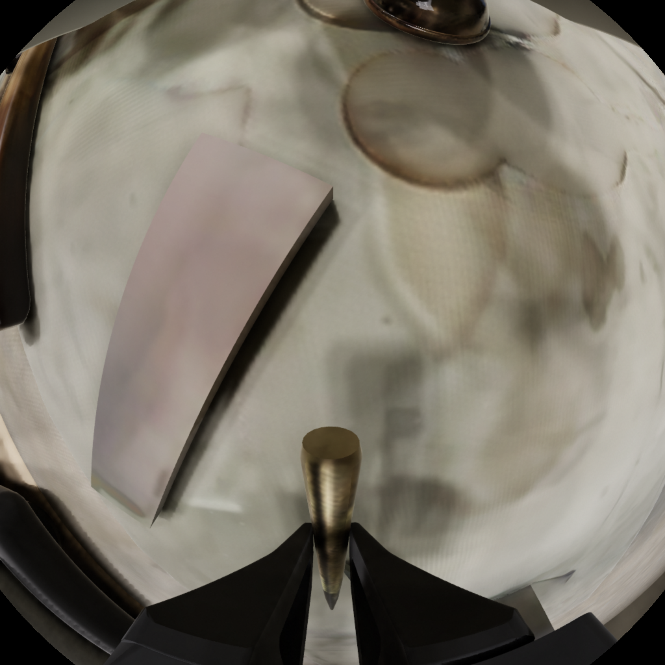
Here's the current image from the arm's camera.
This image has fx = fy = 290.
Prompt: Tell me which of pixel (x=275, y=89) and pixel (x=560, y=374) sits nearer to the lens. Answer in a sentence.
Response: Pixel (x=275, y=89) is closer to the camera.

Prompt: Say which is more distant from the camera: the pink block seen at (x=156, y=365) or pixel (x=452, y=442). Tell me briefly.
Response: pixel (x=452, y=442)

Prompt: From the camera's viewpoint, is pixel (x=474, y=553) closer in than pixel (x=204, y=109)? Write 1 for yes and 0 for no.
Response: 0

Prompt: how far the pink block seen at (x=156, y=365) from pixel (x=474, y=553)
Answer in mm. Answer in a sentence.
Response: I get 255 mm.

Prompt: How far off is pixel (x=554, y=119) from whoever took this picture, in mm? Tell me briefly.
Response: Looks like 101 mm.

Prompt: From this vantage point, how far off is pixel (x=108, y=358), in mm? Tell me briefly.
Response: Close to 110 mm.

